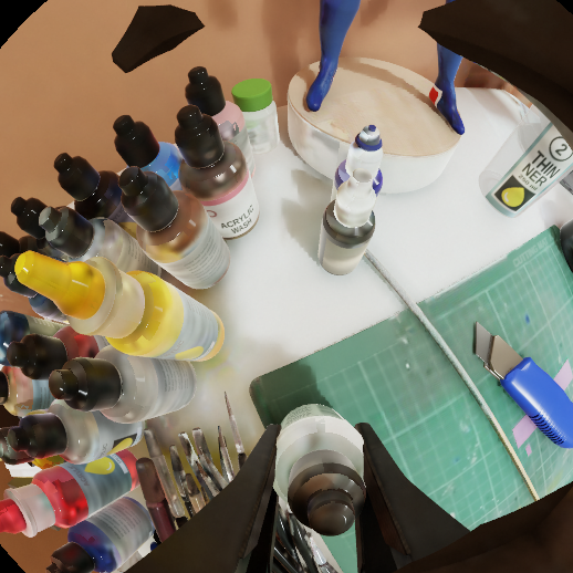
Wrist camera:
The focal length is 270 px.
distance camera the brown paint bottle @ (206, 174)
(1) 11 centimeters (2) 7 centimeters
1
For this image, determine the depth of the tall yellow paint bottle @ (158, 313).
(1) 2 centimeters (2) 8 centimeters (3) 4 centimeters
2
Estimate the distance from the camera to the light grey paint bottle @ (132, 394).
(1) 9 centimeters (2) 18 centimeters (3) 36 centimeters (4) 72 centimeters
1
Is the small ink bottle @ (353, 210) nearer than 20 centimeters to the camera or not?
(1) No (2) Yes
2
Does the gap between the lens and the blue utility knife @ (552, 423) exceed 6 centimeters?
(1) No (2) Yes
2
Do you think point (559, 253) or point (346, 540) is closer to the camera?
(1) point (559, 253) (2) point (346, 540)
2
Straight-line distance, the tall yellow paint bottle @ (158, 313) to the light grey paint bottle @ (132, 394) (cm)? Roughly is fine.
4 centimeters
Report the depth value at point (430, 438).
(1) 12 centimeters (2) 7 centimeters
1
